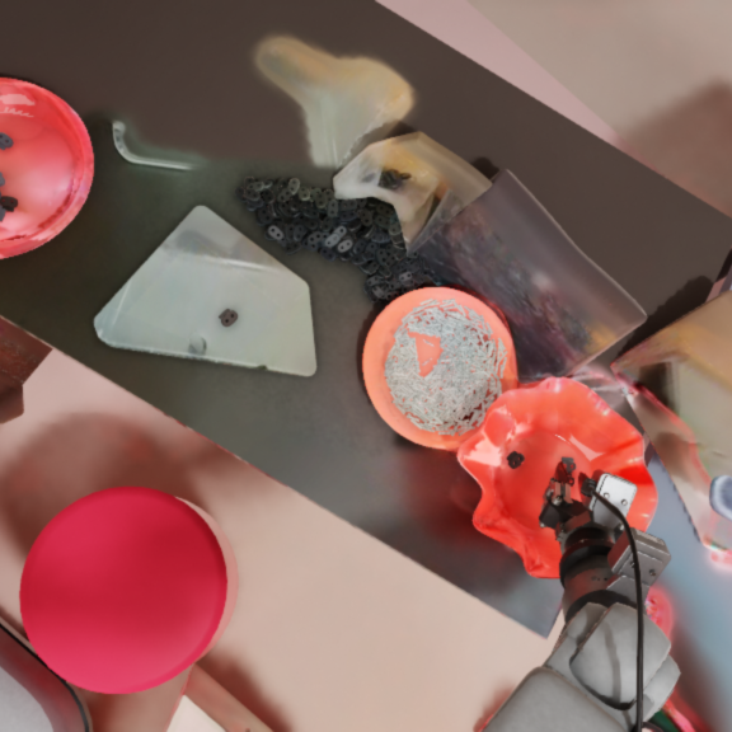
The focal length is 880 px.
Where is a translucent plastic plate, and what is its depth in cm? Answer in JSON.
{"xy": [266, 331], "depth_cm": 104.7}
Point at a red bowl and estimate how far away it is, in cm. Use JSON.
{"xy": [41, 144], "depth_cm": 105.0}
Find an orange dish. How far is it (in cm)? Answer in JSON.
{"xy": [389, 320], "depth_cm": 106.1}
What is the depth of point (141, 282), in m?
1.035
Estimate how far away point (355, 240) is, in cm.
108.6
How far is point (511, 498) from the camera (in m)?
1.051
